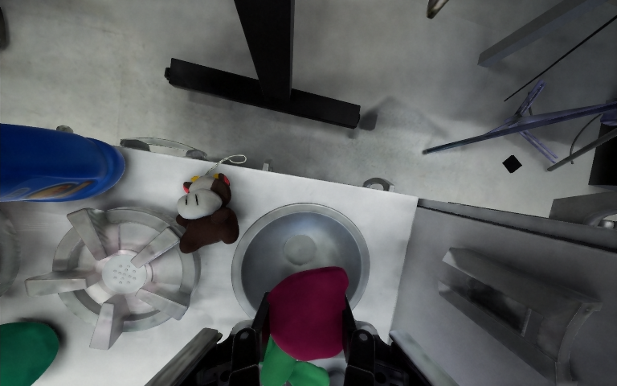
- the camera and the blue detergent bottle near <69, 167> more than 7 centimetres apart?
- Yes.
- What is the distance between the camera and the point at <427, 145>? A rough figure will do.
- 67 centimetres.
- Does the point at <318, 154> fall at a range of less than 100 centimetres from the camera?
- Yes.
- Give the depth of the point at <340, 253> relative to the camera. A rough figure will do.
- 26 centimetres.
- Need to know if the point at <558, 17> is further from the camera than the point at <241, 309>.
- Yes.
- Is the point at <422, 325> nearer than 40 centimetres to the camera or not?
- Yes.
- Give the depth of the point at <393, 239> relative to the camera. A rough figure will do.
- 22 centimetres.
